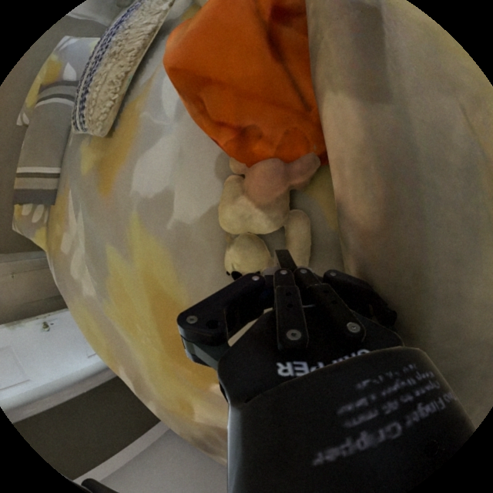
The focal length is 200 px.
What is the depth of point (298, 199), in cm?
22.2
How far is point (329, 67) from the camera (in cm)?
9.1
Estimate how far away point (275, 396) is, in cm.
3.7
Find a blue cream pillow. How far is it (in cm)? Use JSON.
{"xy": [106, 98], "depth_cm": 29.0}
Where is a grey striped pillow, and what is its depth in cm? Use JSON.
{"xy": [33, 189], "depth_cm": 49.2}
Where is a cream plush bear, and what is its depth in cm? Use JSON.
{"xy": [266, 209], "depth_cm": 19.7}
